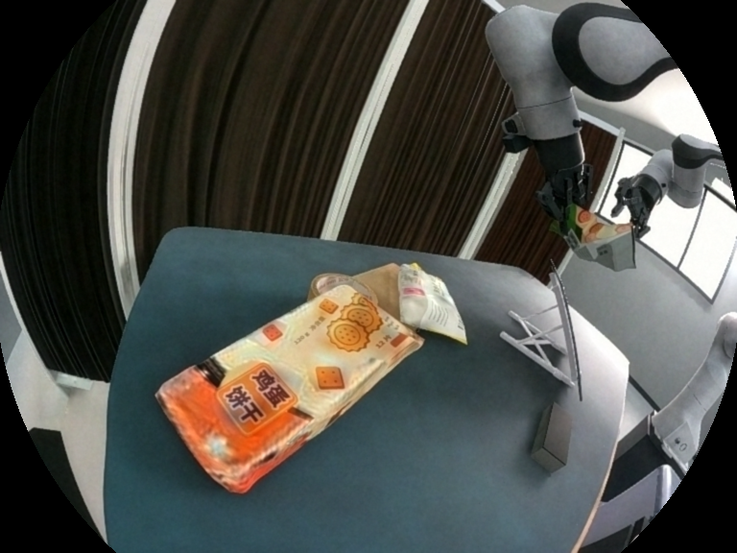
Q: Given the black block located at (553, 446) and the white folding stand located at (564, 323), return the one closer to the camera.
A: The black block is nearer the lens.
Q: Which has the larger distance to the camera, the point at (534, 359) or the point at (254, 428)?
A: Farther: the point at (534, 359)
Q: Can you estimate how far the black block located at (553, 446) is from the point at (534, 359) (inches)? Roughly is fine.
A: Estimated: 9 inches.
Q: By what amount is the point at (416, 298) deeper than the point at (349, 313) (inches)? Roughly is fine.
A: Roughly 7 inches farther from the camera.
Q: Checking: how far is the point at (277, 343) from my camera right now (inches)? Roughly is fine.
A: That's 8 inches.
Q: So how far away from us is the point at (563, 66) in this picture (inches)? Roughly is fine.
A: It's about 5 inches away.
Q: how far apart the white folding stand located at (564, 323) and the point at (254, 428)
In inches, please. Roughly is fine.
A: Roughly 20 inches in a straight line.
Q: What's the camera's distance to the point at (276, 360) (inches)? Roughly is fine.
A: I'd estimate 8 inches.
